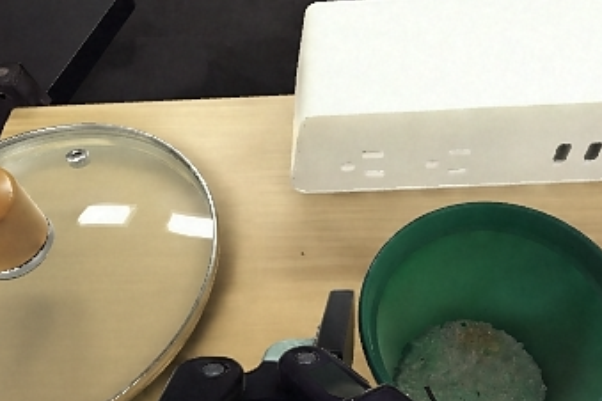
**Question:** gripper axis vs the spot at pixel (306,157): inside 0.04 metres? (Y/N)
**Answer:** N.

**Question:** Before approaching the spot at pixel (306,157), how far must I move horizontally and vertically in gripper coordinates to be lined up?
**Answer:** Left 0.074 metres / up 0.031 metres.

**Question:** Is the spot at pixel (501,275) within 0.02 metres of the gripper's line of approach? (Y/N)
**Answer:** Y.

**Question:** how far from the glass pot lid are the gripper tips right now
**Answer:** Roughly 0.193 metres.

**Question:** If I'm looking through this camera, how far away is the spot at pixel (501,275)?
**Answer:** Roughly 0.188 metres.

